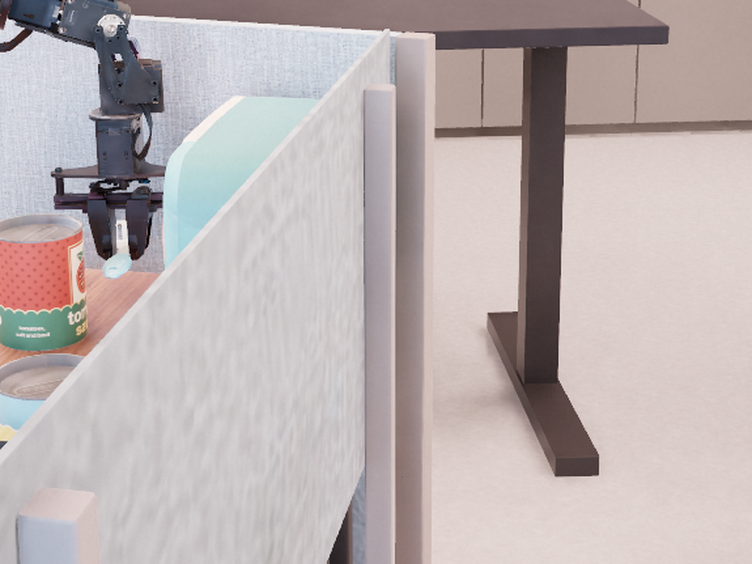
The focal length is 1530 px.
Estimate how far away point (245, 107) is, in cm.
111.4
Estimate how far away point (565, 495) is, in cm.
236.0
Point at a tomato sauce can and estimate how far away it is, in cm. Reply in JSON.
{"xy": [39, 322], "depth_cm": 106.4}
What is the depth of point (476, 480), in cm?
241.3
